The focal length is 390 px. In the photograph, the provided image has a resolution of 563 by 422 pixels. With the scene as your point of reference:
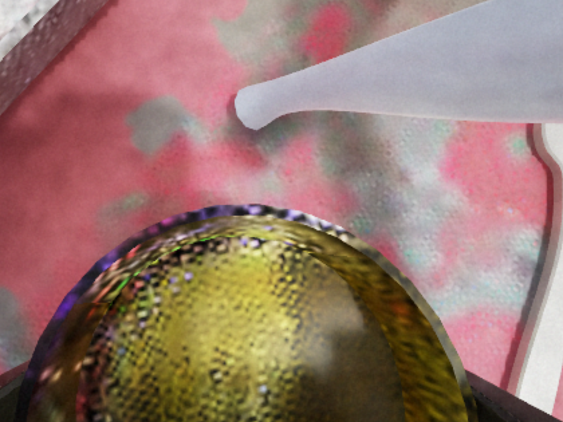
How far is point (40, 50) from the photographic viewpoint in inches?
4.78

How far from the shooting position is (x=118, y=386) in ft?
0.277

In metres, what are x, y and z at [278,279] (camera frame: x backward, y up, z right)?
(-0.093, -0.016, -0.001)

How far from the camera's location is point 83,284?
0.211ft

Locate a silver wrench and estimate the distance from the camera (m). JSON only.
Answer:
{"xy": [542, 354], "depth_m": 0.131}

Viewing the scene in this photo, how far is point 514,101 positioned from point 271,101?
0.077 metres

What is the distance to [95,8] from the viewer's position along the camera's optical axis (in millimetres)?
133

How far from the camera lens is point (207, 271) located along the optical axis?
0.091m

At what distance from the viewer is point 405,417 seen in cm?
9.1

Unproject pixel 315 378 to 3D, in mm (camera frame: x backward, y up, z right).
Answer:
(-90, -38, 8)

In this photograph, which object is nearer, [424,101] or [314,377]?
[424,101]

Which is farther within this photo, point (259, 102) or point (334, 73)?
point (259, 102)

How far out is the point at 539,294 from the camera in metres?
0.137

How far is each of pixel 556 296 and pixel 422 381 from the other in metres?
0.081

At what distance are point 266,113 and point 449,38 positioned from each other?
0.245 feet

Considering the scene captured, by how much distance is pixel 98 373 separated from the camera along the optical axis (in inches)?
3.32

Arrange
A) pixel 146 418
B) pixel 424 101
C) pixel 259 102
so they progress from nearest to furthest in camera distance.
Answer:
pixel 424 101 < pixel 146 418 < pixel 259 102
